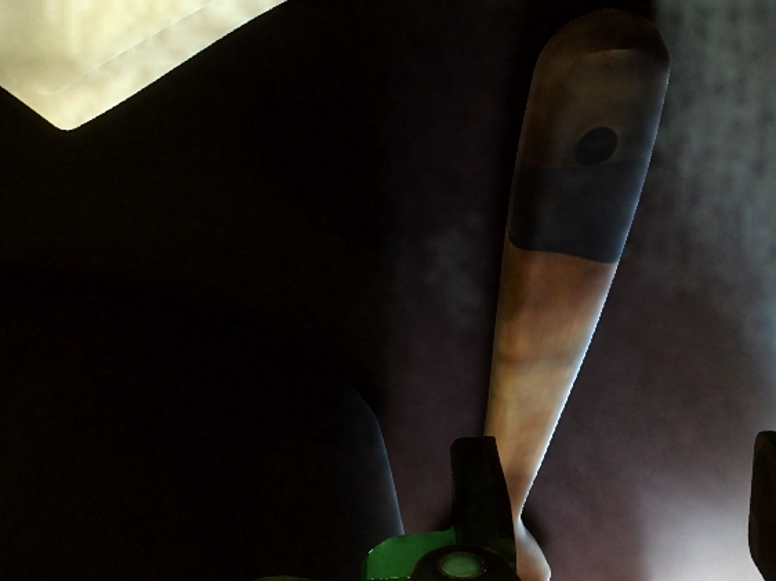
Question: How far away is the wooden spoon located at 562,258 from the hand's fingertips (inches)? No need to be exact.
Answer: about 2 in

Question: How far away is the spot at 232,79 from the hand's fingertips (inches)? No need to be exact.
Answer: about 3 in

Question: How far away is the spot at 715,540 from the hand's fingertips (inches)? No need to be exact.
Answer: about 9 in

